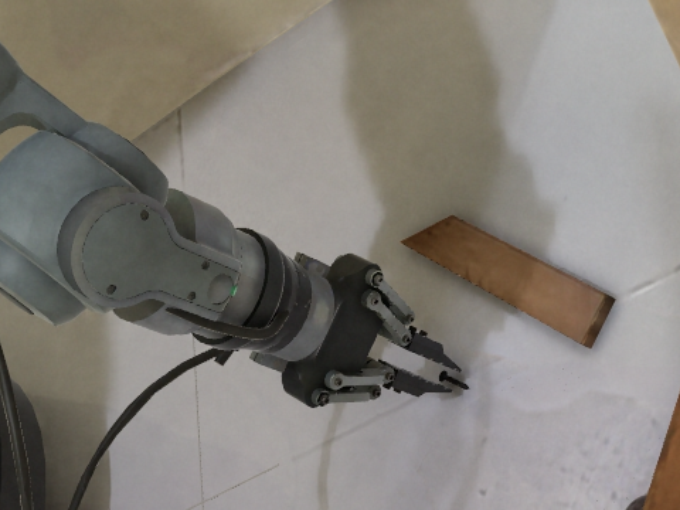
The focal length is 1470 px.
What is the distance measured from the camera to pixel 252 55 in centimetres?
122.7

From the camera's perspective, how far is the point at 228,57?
4.031 feet

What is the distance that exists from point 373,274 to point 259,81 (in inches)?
15.45

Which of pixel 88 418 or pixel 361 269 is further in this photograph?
pixel 88 418

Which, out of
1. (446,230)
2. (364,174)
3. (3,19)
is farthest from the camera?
(3,19)

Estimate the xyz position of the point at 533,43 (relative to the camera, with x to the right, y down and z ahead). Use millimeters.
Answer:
(132, -145, 1002)

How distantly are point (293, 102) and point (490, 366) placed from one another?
33.0 centimetres

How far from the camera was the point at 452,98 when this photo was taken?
1.04 m

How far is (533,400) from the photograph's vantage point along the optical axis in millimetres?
901

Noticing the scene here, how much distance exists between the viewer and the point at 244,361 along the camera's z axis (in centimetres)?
110.5

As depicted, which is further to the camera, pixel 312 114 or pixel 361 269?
pixel 312 114

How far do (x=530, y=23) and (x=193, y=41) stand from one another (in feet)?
1.05

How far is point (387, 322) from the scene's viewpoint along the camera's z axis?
2.869 feet

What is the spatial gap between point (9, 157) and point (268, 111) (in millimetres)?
476

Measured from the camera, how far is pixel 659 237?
87.5 cm

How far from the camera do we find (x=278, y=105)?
1180 millimetres

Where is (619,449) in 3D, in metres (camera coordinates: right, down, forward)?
(0.161, 0.112, 0.845)
